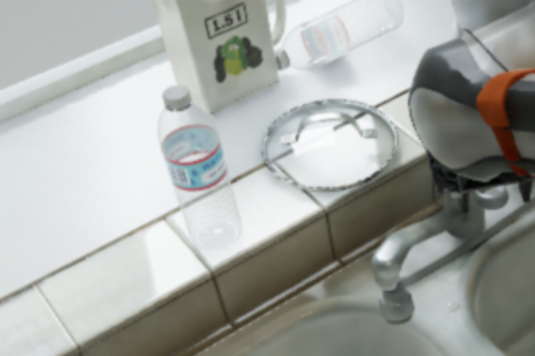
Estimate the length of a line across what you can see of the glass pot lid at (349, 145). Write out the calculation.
Real size ≈ 16.9 cm
Edges: (261, 145), (397, 145)
Size in the image = 397 − 261 = 136 px
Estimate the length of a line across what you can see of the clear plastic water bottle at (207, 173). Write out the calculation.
Real size ≈ 5.9 cm
Edges: (172, 183), (227, 168)
Size in the image = √((227 − 172)² + (183 − 168)²) = 57 px
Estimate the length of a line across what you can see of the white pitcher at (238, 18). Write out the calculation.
Real size ≈ 16.6 cm
Edges: (164, 40), (286, 4)
Size in the image = √((286 − 164)² + (40 − 4)²) = 127 px
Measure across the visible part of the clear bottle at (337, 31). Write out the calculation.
Real size ≈ 5.9 cm
Edges: (327, 11), (347, 51)
Size in the image = √((347 − 327)² + (51 − 11)²) = 45 px
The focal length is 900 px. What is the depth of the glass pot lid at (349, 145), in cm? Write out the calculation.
Distance = focal length × real size ÷ size in the image = 900 × 16.9 ÷ 136 = 111.8 cm
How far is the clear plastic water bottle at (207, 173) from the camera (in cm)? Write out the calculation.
Distance = focal length × real size ÷ size in the image = 900 × 5.9 ÷ 57 = 93.2 cm
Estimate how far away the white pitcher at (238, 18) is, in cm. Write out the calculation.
Distance = focal length × real size ÷ size in the image = 900 × 16.6 ÷ 127 = 117.6 cm
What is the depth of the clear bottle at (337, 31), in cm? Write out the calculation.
Distance = focal length × real size ÷ size in the image = 900 × 5.9 ÷ 45 = 118.0 cm
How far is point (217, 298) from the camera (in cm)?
101.7
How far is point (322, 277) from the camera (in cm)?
109.4
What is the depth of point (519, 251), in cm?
114.1
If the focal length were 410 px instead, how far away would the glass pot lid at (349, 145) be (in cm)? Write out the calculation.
Distance = focal length × real size ÷ size in the image = 410 × 16.9 ÷ 136 = 50.9 cm
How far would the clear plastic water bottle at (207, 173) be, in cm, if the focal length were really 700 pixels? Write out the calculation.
Distance = focal length × real size ÷ size in the image = 700 × 5.9 ÷ 57 = 72.5 cm
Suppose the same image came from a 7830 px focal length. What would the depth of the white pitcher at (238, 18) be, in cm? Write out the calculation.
Distance = focal length × real size ÷ size in the image = 7830 × 16.6 ÷ 127 = 1023.4 cm
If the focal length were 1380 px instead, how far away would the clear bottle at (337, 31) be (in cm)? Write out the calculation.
Distance = focal length × real size ÷ size in the image = 1380 × 5.9 ÷ 45 = 180.9 cm
